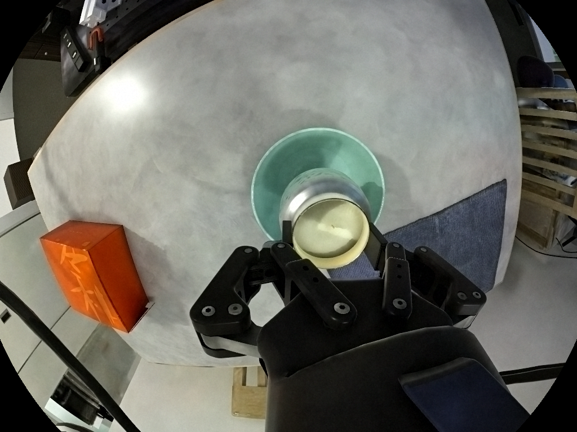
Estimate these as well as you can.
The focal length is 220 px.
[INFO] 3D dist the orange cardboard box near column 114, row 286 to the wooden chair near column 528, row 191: 48.6 inches
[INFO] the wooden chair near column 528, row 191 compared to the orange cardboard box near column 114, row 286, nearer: The orange cardboard box
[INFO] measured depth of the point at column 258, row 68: 9.4 inches
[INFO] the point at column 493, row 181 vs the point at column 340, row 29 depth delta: 2.9 inches
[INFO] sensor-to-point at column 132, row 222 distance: 12.8 inches
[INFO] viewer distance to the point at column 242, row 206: 12.3 inches
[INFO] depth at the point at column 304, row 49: 8.9 inches
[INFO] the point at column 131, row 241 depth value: 13.4 inches
